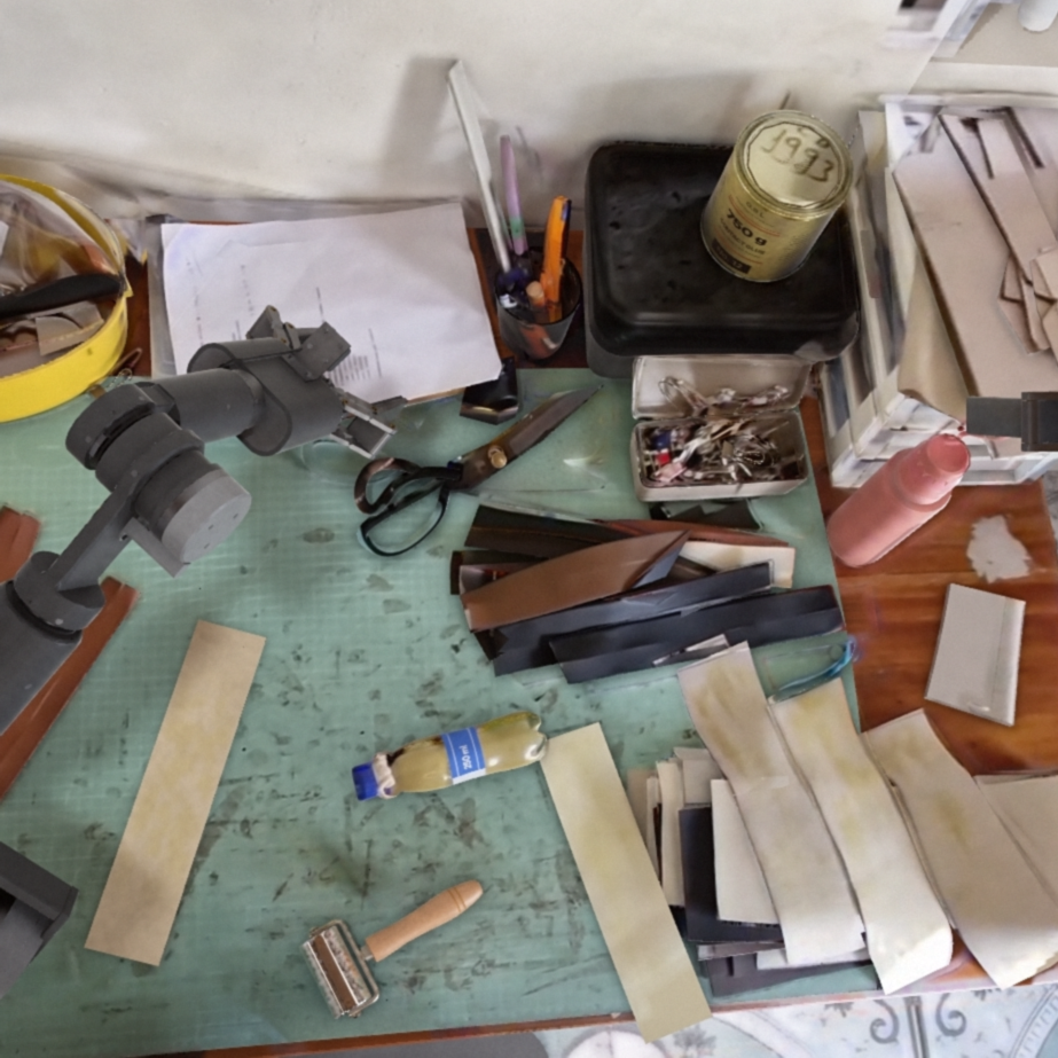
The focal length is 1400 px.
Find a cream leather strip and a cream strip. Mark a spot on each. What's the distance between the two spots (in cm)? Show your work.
Cream leather strip: pixel (157, 814), depth ≈ 124.4 cm
Cream strip: pixel (792, 890), depth ≈ 128.1 cm
Offset across the image ≈ 57.4 cm
Depth offset = 128.1 - 124.4 = 3.7 cm
Straight-line distance = sqrt(offset across the image^2 + depth offset^2) = sqrt(57.4^2 + 3.7^2) = 57.5 cm
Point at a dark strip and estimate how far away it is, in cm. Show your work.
Position in the image: (598, 644)
Opposite edges: (557, 660), (838, 605)
Span in the image = sqrt((838 - 557)^2 + (660 - 605)^2) = 286 px
Physical span ≈ 29.1 cm
Distance from the camera = focal length * physical span / span in the image = 1400 * 29.1 / 286 = 142.4 cm
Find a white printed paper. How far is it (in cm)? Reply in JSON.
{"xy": [392, 289], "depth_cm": 140.6}
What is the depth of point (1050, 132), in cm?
136.2
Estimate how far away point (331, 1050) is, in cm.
120.7
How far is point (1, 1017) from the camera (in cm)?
117.3
